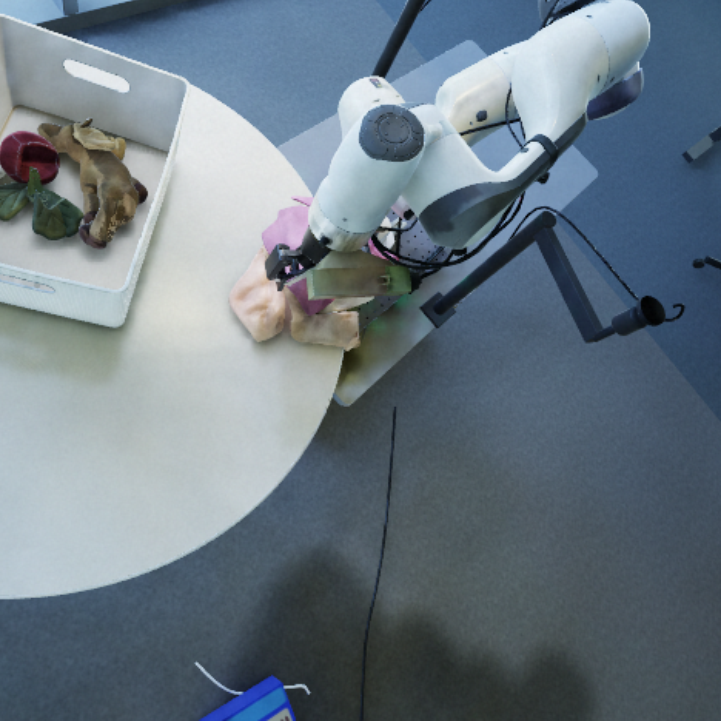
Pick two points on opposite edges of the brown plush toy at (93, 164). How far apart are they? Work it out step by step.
True size ≈ 17.0 cm
Endpoints: (77, 123), (119, 227)
Size in pixels = √((119 − 77)² + (227 − 123)²) = 112 px
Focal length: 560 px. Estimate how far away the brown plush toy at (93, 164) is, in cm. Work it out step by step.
Distance from the camera = focal length × true size / size in pixels = 560 × 17.0 / 112 = 85.0 cm
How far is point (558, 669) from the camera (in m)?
2.056
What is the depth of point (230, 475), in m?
0.843
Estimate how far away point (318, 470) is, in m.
2.021
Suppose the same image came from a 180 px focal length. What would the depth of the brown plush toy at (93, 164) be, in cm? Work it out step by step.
Distance from the camera = focal length × true size / size in pixels = 180 × 17.0 / 112 = 27.3 cm
